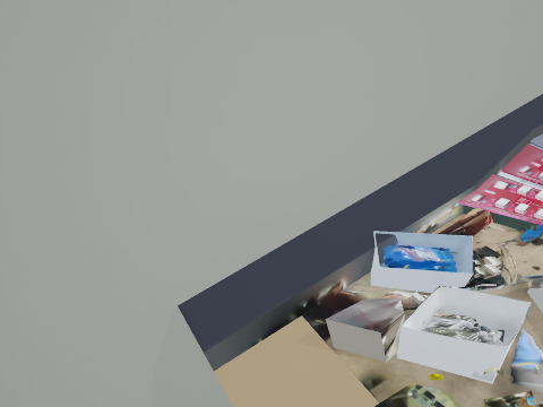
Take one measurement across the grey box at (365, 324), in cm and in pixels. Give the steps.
Real size ≈ 10.0 cm
Edge pixels: (364, 299), (367, 356)
Size in pixels = √((367 - 364)² + (356 - 299)²) = 57 px
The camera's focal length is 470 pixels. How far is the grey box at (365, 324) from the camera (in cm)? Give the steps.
Depth = focal length · real size / size in pixels = 470 · 10.0 / 57 = 82.5 cm
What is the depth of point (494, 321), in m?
0.804
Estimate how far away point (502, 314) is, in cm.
79.3
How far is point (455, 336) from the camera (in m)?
0.775
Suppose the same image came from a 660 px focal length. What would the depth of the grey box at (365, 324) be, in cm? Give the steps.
Depth = focal length · real size / size in pixels = 660 · 10.0 / 57 = 115.8 cm
